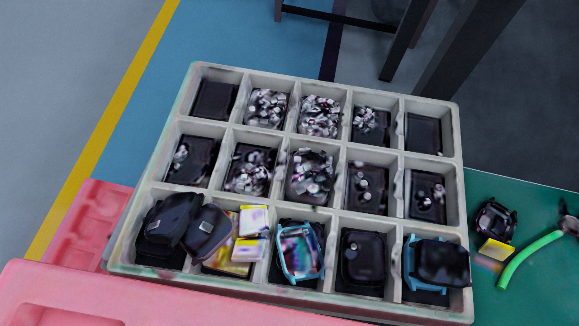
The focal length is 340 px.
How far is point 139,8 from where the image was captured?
3.989 ft

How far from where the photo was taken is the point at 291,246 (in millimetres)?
293

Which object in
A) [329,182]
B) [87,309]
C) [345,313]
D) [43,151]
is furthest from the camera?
[43,151]

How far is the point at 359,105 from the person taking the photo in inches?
15.33

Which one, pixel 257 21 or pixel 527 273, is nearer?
pixel 527 273

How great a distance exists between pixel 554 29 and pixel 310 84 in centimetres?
140.6

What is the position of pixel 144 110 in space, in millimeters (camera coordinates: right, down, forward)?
(-431, -155, 1019)

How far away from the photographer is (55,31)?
3.745 feet

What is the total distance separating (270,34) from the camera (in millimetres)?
1195

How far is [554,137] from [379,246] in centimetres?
107.3

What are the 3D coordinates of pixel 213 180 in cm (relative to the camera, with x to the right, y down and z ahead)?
(-7.1, 1.6, 31.9)

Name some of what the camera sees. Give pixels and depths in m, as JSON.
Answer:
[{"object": "black watch", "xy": [367, 255], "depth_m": 0.301}, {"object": "open blue watch", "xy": [307, 266], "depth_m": 0.286}]

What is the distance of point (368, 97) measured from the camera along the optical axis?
1.253 ft

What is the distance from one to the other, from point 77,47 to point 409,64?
109.9 cm

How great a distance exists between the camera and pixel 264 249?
0.982ft

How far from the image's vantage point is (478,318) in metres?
0.343

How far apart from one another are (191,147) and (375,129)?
0.646ft

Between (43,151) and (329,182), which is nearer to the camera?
(329,182)
